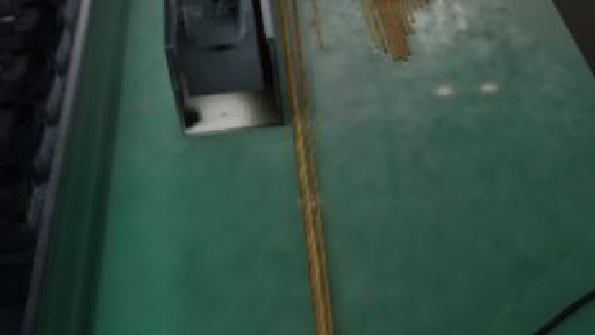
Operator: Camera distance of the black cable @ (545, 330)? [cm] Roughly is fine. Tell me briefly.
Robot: Roughly 40 centimetres from the viewpoint.
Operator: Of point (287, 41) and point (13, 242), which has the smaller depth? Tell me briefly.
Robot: Closer: point (13, 242)
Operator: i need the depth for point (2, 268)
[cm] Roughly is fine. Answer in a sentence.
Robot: The camera is 41 centimetres from point (2, 268).
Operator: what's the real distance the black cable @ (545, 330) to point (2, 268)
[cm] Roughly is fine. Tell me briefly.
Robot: Roughly 25 centimetres in a straight line.
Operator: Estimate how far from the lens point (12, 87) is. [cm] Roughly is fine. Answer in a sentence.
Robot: Its depth is about 46 centimetres.
